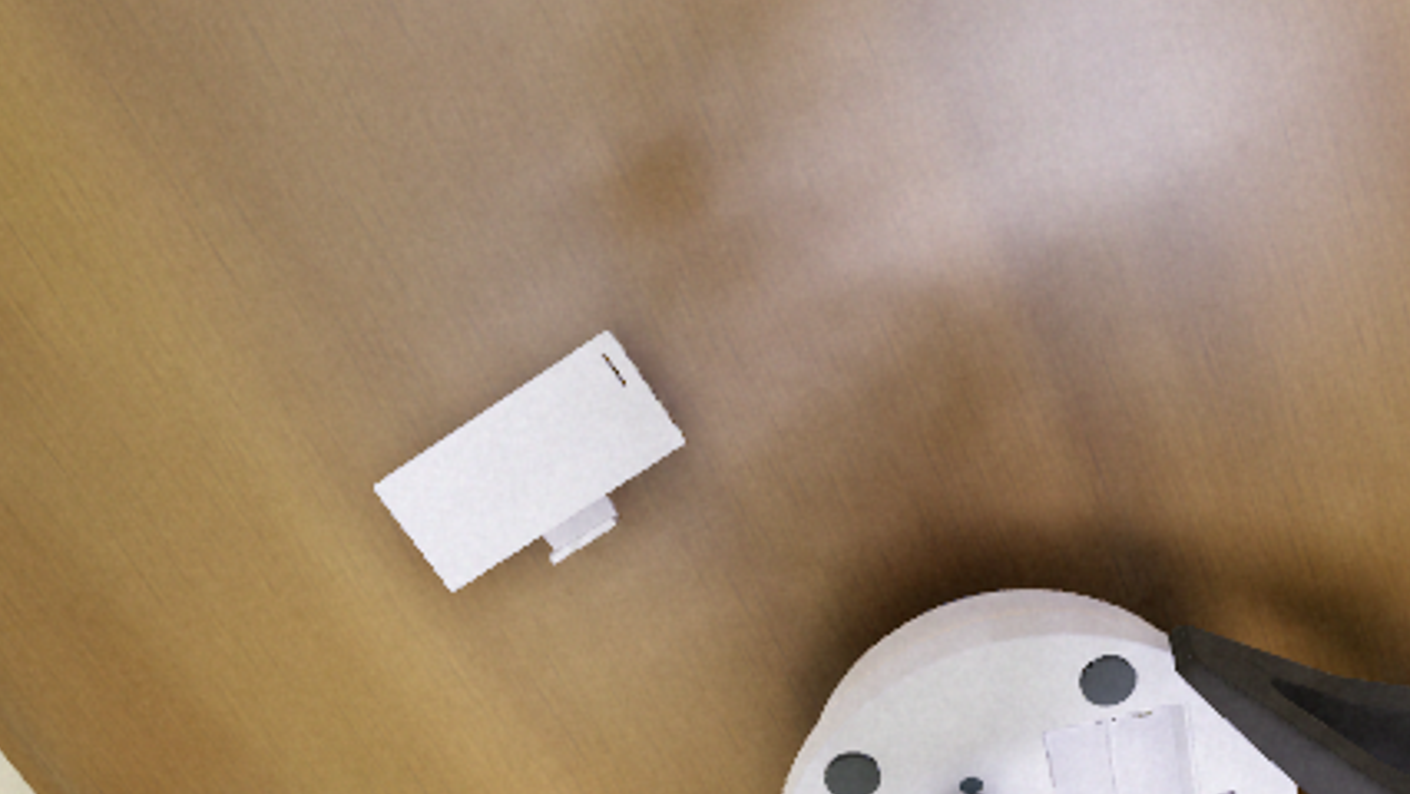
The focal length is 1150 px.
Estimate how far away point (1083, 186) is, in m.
0.196
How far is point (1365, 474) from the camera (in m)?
0.216
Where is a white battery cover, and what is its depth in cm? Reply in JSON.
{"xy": [508, 487], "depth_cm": 20.7}
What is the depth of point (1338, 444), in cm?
21.4
